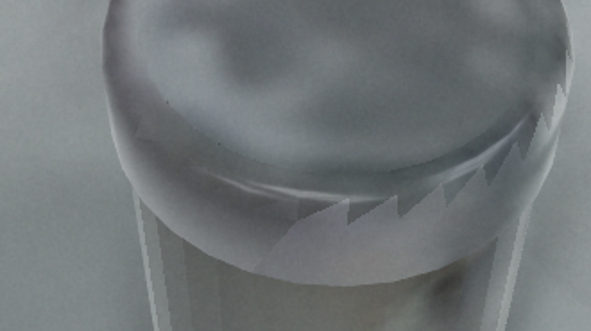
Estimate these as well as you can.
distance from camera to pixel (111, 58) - 179 mm
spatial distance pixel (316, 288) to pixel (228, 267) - 12 mm
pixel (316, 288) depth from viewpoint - 180 mm
